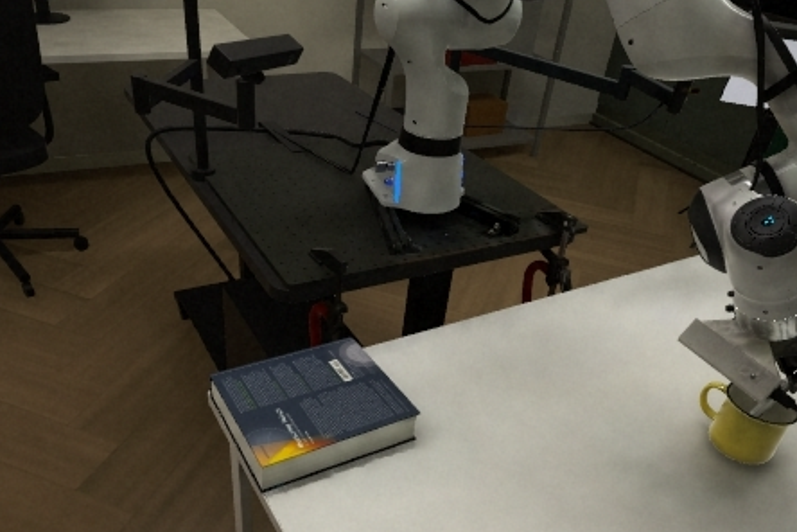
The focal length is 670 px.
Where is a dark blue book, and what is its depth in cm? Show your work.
Pixel: (324, 392)
Endpoints: (231, 435), (390, 380)
Span in the image = sqrt((390 - 231)^2 + (435 - 380)^2) = 168 px
True span ≈ 24.2 cm
Distance from the camera = focal length * true span / span in the image = 670 * 24.2 / 168 = 96.5 cm
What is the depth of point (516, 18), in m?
1.108
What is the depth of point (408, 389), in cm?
104.5
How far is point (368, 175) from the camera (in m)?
1.367
